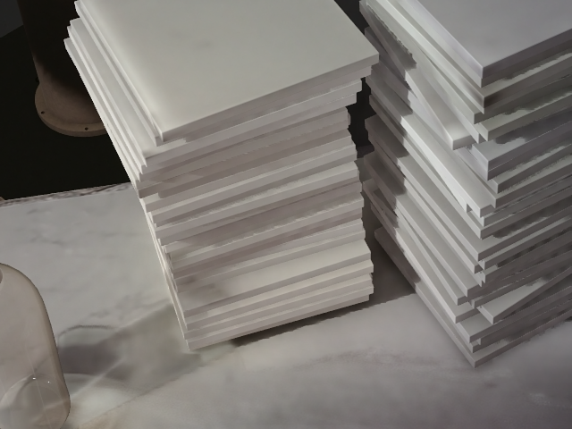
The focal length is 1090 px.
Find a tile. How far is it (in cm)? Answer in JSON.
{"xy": [327, 157], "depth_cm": 76.5}
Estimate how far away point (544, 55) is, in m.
0.66
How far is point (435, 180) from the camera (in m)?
0.77
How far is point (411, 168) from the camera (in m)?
0.80
